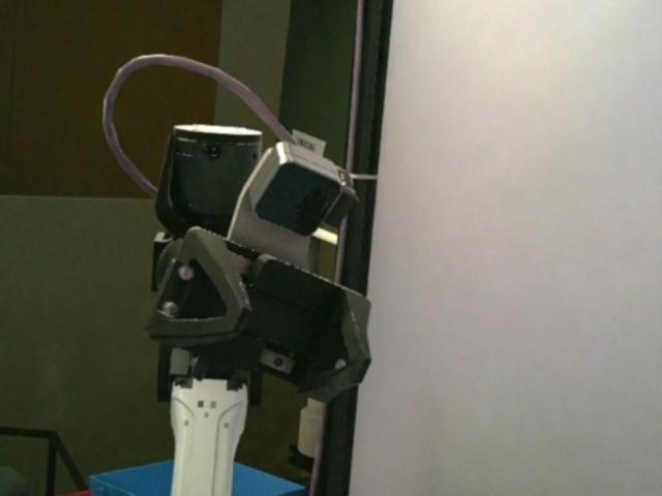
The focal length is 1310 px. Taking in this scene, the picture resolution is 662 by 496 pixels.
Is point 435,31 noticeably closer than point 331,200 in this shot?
No

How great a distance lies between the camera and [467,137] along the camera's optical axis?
121.3 cm

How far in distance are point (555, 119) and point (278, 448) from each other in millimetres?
1554

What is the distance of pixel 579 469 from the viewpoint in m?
1.088

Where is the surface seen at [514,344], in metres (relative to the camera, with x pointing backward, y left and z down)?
(-1.155, -0.161, 0.085)

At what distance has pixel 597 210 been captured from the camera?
1.075m

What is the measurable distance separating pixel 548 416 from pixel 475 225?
19.2cm

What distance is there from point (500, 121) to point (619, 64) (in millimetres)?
147

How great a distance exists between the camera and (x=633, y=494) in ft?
3.408

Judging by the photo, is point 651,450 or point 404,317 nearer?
point 651,450

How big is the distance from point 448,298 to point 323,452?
24.3cm

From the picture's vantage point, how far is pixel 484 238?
119.0cm

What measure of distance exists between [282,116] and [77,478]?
69.6 centimetres

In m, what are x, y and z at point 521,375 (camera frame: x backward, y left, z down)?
(-1.147, -0.167, 0.112)

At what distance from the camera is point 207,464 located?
1054 mm

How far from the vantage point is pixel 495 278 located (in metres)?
1.177

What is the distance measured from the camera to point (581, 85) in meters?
1.091

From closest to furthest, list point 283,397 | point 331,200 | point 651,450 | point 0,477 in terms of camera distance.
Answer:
point 331,200
point 651,450
point 0,477
point 283,397

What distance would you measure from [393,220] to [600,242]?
0.283 m

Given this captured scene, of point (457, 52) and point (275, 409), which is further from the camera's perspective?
point (275, 409)

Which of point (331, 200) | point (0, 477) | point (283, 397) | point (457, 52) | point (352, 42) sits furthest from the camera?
point (283, 397)

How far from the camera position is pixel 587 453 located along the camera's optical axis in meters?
1.081

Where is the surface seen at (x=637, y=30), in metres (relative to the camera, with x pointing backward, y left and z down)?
(-1.041, -0.243, -0.172)
